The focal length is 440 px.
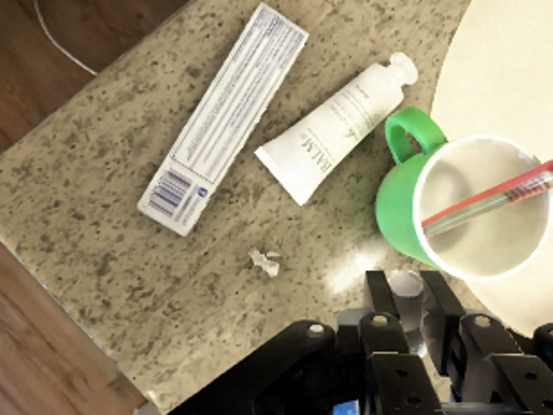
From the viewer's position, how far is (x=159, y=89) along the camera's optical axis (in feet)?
0.982

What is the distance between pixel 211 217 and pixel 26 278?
102.2 centimetres

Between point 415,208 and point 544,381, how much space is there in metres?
0.137

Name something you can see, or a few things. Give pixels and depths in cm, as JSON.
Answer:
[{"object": "white tube", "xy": [317, 156], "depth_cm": 28.1}, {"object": "long white toothpaste box", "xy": [190, 183], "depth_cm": 27.1}]

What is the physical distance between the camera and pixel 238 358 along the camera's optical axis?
0.303 meters

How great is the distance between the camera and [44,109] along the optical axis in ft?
3.705

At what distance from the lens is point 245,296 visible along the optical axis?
303 mm

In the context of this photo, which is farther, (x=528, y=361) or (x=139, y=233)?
(x=139, y=233)

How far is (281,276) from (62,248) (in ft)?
0.474

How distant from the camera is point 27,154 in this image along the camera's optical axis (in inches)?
11.64

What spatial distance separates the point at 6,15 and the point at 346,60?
112.0 centimetres

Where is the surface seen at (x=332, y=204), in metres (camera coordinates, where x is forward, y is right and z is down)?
(0.305, 0.039, -0.001)

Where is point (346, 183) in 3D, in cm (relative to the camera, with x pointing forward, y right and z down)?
(30.5, 4.9, -1.6)

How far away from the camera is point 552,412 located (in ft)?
0.258

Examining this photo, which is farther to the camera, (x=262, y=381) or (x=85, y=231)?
(x=85, y=231)

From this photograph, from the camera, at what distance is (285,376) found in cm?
10.2

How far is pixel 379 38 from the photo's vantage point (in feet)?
1.003

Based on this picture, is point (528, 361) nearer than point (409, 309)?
Yes
